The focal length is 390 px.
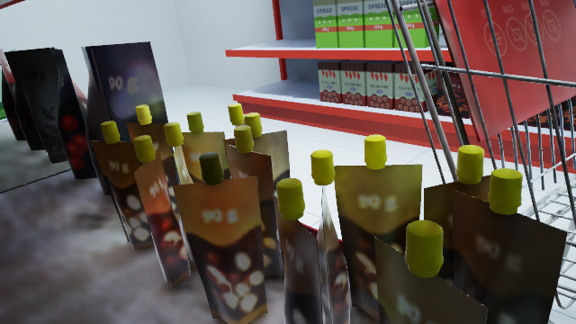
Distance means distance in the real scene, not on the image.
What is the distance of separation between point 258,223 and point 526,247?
0.194 meters

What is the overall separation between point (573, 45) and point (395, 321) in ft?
1.543

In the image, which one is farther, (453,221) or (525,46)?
(525,46)

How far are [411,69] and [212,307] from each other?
179.0 centimetres

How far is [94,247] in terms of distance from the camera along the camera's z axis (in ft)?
1.666

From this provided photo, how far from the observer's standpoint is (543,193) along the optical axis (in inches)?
55.23

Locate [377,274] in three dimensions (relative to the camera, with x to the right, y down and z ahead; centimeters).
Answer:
(5.2, 6.5, 22.5)

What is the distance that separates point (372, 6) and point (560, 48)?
160.5 cm

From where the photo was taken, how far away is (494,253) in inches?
9.48

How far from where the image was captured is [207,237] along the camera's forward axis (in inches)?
12.89

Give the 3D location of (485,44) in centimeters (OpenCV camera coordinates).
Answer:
(20.5, -12.2, 40.4)

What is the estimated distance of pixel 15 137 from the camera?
3.476 feet

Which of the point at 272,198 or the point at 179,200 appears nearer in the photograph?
the point at 179,200

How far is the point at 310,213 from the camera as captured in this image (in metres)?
1.452

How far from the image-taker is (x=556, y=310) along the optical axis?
2.997ft

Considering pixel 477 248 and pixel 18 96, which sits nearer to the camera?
pixel 477 248

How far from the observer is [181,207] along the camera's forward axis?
1.056 ft
